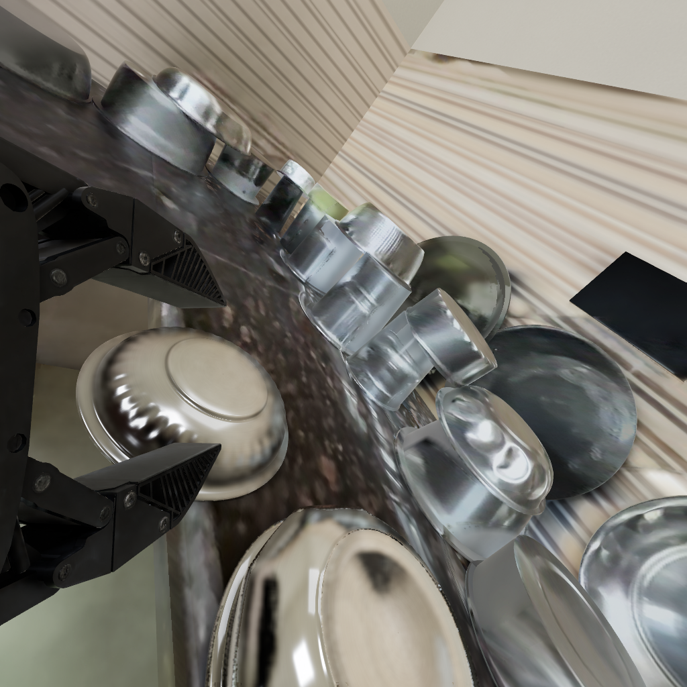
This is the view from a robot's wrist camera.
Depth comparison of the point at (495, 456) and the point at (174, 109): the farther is the point at (174, 109).
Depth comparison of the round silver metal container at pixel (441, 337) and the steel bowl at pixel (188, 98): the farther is the steel bowl.
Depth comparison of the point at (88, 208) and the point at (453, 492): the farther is the point at (453, 492).
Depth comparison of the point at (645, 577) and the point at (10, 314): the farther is the point at (645, 577).
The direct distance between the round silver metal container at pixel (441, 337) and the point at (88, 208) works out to 390 mm.
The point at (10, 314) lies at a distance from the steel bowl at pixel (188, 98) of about 826 mm.
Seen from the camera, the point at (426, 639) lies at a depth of 198 mm.
